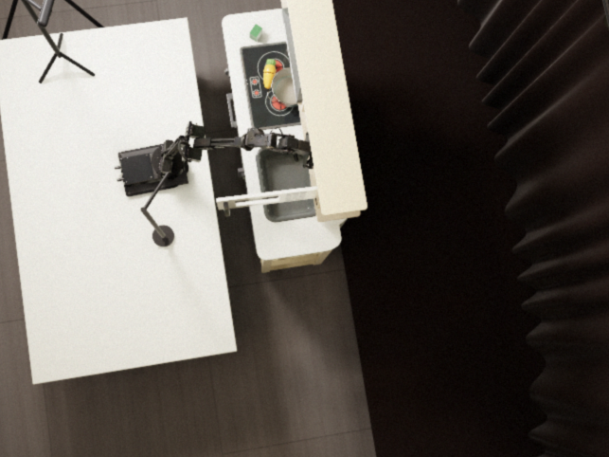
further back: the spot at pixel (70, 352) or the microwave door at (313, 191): The spot at pixel (70, 352).
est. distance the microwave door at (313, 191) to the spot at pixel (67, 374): 1.01 metres.
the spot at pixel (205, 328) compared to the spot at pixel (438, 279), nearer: The spot at pixel (205, 328).
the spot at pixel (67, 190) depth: 2.57 metres.
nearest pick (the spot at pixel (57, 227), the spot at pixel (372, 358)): The spot at pixel (57, 227).
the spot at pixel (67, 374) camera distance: 2.49 metres.
